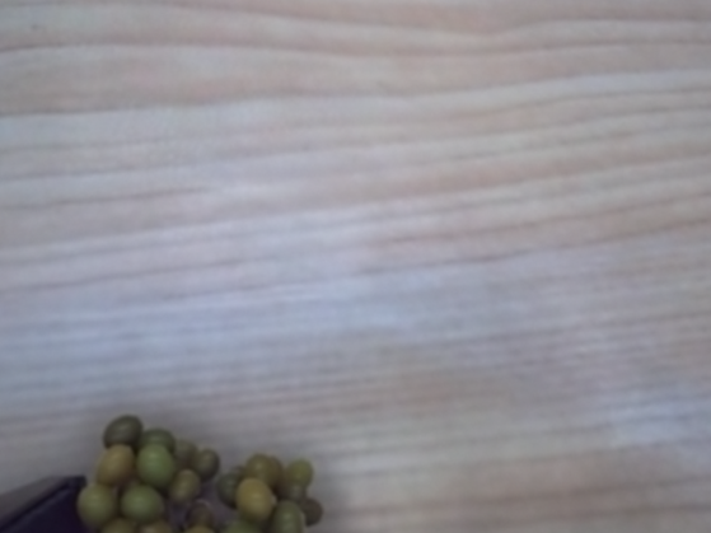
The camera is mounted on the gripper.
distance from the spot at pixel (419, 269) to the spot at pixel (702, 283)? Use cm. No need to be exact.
6 cm

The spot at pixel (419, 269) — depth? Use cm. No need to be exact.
11 cm

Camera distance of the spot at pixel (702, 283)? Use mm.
130 mm

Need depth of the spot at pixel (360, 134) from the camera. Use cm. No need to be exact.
13 cm

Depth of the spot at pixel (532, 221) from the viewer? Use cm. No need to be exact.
13 cm

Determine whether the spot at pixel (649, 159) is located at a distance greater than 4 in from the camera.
yep

